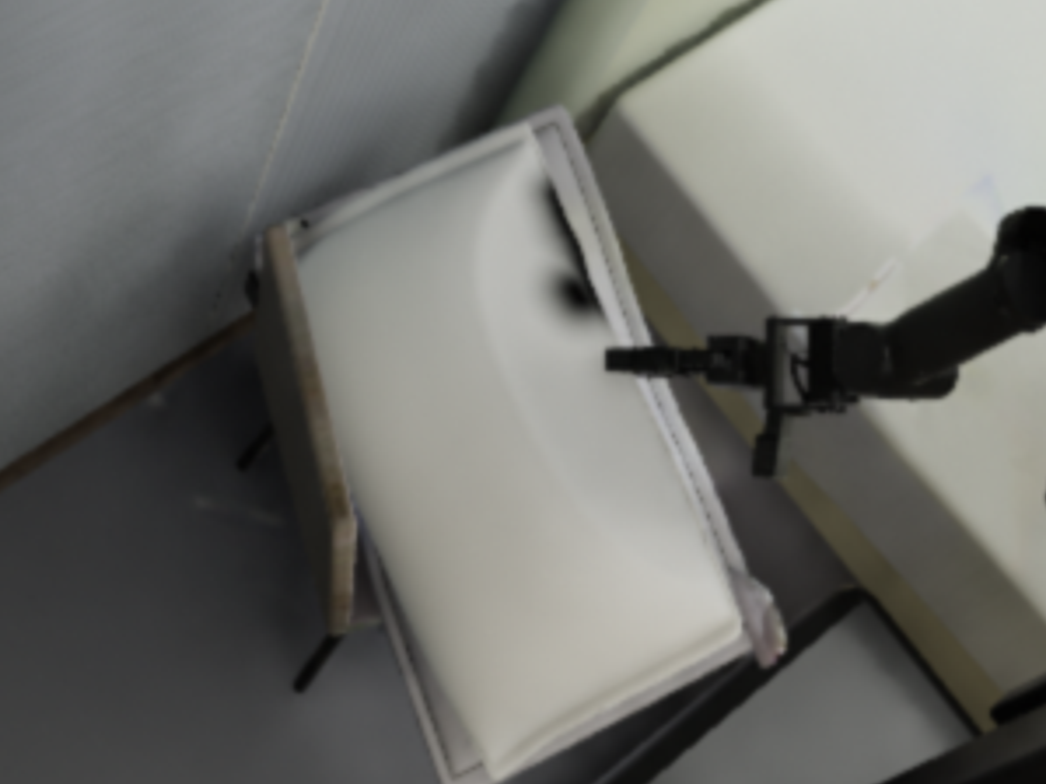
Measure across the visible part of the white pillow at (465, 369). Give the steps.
Actual span ≈ 66.8 cm
Opposite edges: (384, 182), (613, 706)
Span in pixels = √((613 - 384)² + (706 - 182)²) = 572 px
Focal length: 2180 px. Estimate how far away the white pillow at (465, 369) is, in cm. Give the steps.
Distance = focal length × actual span / span in pixels = 2180 × 66.8 / 572 = 254.6 cm
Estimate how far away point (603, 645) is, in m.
2.35
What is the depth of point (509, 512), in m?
2.35
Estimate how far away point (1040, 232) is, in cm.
216.2
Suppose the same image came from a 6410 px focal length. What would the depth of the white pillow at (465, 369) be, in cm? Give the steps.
Distance = focal length × actual span / span in pixels = 6410 × 66.8 / 572 = 748.6 cm
